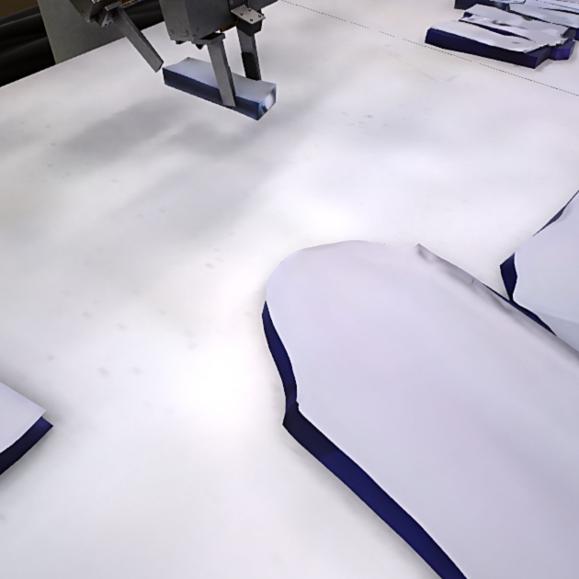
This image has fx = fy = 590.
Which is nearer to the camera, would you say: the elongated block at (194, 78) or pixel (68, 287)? Pixel (68, 287), by the look of it.
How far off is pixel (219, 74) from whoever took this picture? The depth is 78 cm.
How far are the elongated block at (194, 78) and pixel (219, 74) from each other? The distance is about 6 cm.
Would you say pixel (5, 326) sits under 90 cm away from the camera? yes
